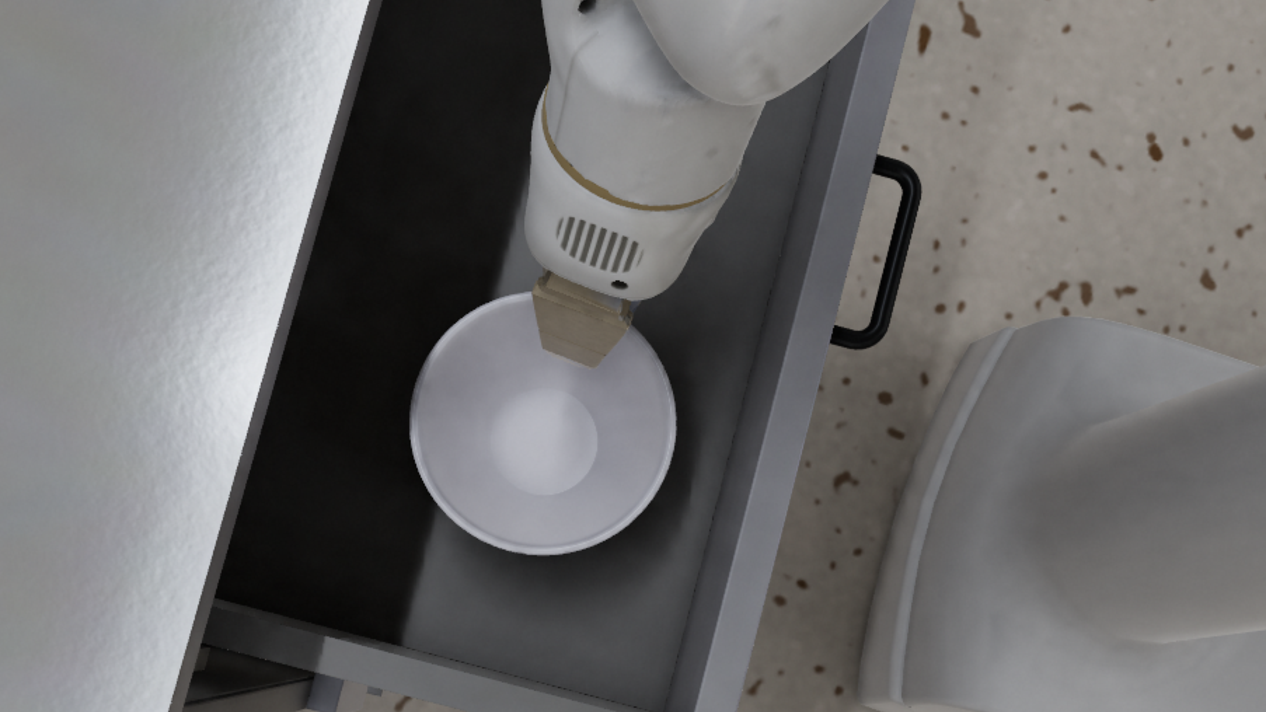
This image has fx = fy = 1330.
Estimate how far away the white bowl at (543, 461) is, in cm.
64.5
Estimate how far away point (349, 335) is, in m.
0.713
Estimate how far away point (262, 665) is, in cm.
82.2
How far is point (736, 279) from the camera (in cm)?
72.3
